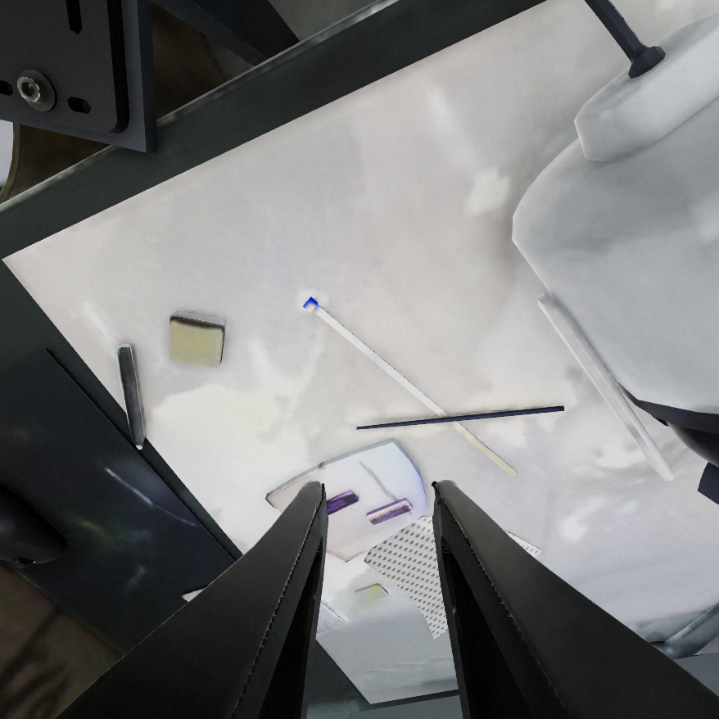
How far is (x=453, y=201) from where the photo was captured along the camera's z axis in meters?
0.215

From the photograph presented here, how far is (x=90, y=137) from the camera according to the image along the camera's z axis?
0.201 metres

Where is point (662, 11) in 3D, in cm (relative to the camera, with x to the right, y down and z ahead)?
(13.6, -15.6, 17.2)

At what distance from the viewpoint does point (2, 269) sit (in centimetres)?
25.0

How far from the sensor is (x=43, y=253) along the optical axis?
0.242 m

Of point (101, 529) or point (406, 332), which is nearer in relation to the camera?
point (406, 332)

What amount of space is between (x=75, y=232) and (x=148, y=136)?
0.079m

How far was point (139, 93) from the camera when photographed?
191 mm

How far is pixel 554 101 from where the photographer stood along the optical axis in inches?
7.48

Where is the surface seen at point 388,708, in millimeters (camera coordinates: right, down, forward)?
(33, 383, 426)

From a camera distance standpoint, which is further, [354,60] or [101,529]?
[101,529]

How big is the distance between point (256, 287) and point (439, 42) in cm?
15.8

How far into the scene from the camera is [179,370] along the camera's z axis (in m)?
0.278

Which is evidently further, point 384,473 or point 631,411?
point 384,473

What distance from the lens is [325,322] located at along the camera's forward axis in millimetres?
254

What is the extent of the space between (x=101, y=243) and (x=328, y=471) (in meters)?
0.216

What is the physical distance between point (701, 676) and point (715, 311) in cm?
42.8
